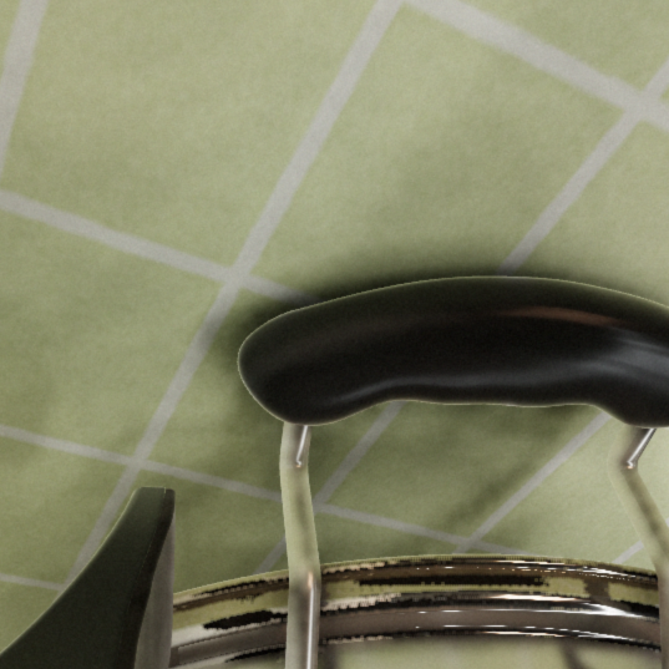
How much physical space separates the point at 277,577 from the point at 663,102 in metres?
0.092

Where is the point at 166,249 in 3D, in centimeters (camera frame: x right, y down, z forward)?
(-2.6, -1.3, 11.5)

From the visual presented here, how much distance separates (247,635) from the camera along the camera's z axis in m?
0.128

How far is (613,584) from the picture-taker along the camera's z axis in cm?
13.8

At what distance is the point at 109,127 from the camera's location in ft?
0.332

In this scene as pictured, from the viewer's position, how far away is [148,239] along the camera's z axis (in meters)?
0.113

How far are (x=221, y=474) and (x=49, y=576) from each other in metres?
0.051

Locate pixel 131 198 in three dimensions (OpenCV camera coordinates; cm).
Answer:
(-2.9, -1.9, 10.9)

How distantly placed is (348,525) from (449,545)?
0.026 m

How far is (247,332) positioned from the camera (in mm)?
128

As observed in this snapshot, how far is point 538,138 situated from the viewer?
114 mm

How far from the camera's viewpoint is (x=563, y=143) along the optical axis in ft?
0.377

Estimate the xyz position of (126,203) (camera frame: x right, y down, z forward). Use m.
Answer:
(-0.030, -0.019, 0.109)

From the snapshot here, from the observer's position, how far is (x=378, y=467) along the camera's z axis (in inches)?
6.13

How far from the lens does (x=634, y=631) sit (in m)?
0.139
